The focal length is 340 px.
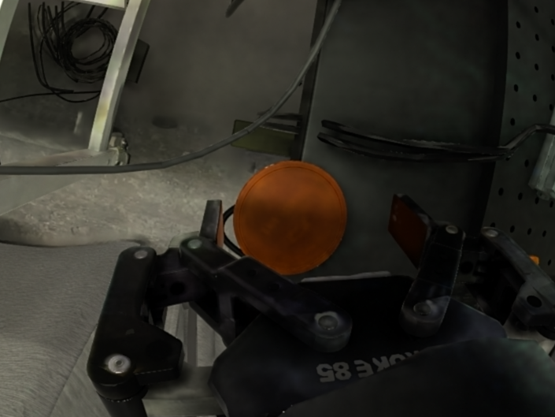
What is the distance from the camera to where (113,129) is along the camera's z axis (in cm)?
89.2

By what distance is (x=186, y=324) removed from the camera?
93.7cm

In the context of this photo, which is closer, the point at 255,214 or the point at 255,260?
the point at 255,260

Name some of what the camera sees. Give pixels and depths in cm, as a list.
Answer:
- round orange coaster (267,225): 19.2 cm

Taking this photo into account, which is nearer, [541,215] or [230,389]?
[230,389]

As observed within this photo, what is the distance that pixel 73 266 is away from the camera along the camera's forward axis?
2.476ft

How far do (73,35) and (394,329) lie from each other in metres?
1.07

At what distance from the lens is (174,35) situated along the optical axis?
86.3 cm

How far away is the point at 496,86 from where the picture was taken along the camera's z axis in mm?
204

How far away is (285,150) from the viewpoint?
0.90 metres

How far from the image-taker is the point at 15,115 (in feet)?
2.67

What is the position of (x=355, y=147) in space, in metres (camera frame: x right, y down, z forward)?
(0.043, -0.033, 0.184)

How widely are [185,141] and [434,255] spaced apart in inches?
36.15

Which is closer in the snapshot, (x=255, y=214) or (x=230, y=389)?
(x=230, y=389)

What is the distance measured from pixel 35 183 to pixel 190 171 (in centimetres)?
58.0

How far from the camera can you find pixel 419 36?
188 millimetres

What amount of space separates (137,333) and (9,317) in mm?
663

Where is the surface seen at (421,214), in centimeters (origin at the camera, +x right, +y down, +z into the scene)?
(6.4, 0.4, 14.4)
